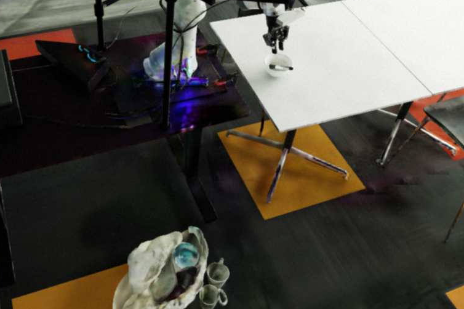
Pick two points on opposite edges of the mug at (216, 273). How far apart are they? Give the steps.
True size ≈ 10.1 cm
Endpoints: (212, 263), (222, 285)
Size in pixels = √((222 − 212)² + (285 − 263)²) = 24 px
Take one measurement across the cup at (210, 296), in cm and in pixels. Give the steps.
True size ≈ 11.1 cm
Endpoints: (200, 301), (223, 291)
Size in pixels = √((223 − 200)² + (301 − 291)²) = 25 px
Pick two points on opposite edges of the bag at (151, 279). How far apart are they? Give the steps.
True size ≈ 41.5 cm
Endpoints: (114, 294), (206, 259)
Size in pixels = √((206 − 114)² + (294 − 259)²) = 98 px
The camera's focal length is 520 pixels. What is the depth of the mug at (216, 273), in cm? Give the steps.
Distance = focal length × true size / size in pixels = 520 × 10.1 / 24 = 218.8 cm
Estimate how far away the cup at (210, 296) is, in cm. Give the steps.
Distance = focal length × true size / size in pixels = 520 × 11.1 / 25 = 230.9 cm
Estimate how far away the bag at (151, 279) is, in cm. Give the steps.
Distance = focal length × true size / size in pixels = 520 × 41.5 / 98 = 220.2 cm
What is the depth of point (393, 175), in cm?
286.0
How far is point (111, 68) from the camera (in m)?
2.171
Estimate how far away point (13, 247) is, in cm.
240.5
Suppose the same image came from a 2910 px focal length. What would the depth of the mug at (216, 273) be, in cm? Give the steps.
Distance = focal length × true size / size in pixels = 2910 × 10.1 / 24 = 1224.6 cm
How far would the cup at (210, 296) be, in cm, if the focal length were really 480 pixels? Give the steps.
Distance = focal length × true size / size in pixels = 480 × 11.1 / 25 = 213.1 cm
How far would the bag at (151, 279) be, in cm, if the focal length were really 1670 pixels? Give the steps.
Distance = focal length × true size / size in pixels = 1670 × 41.5 / 98 = 707.2 cm
